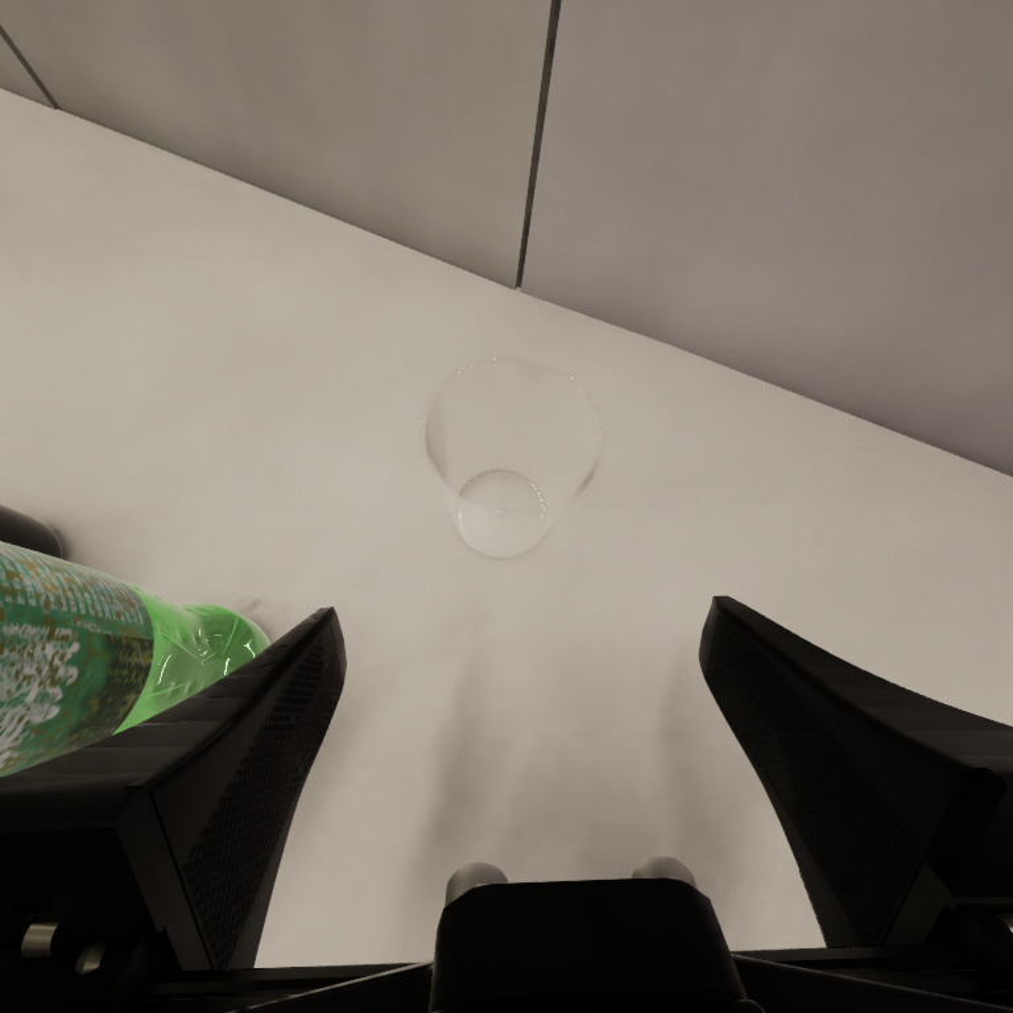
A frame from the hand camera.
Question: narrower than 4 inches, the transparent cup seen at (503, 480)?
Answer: yes

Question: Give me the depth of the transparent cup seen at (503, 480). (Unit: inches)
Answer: 10.7

